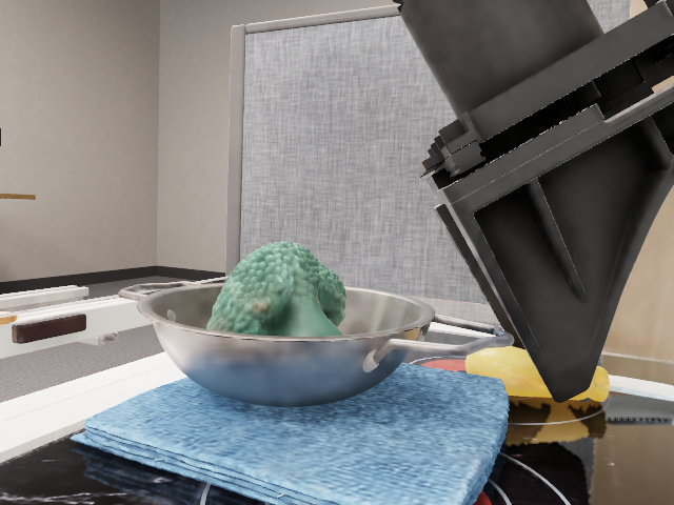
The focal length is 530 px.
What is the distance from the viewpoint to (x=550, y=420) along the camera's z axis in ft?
0.615

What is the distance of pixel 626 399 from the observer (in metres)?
0.213

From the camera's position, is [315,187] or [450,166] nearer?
[450,166]

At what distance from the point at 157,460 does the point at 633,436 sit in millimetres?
150

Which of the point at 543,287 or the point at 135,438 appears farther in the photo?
the point at 543,287

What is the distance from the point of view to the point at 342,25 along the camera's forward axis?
480 mm

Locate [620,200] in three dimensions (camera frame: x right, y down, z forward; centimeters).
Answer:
(9.1, -1.7, 17.2)

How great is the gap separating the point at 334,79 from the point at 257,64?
8.6cm

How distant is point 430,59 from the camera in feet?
0.648

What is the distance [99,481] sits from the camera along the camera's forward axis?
0.135 meters

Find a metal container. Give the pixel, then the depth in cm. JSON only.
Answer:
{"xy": [392, 324], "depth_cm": 20.4}

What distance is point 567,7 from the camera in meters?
0.173

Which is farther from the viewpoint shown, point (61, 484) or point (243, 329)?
point (243, 329)

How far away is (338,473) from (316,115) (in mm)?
412

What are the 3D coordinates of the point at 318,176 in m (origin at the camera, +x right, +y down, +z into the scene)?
(-0.017, -0.071, 0.499)

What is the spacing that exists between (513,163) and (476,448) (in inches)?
3.20

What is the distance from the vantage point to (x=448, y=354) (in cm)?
13.8

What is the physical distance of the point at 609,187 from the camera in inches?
6.74
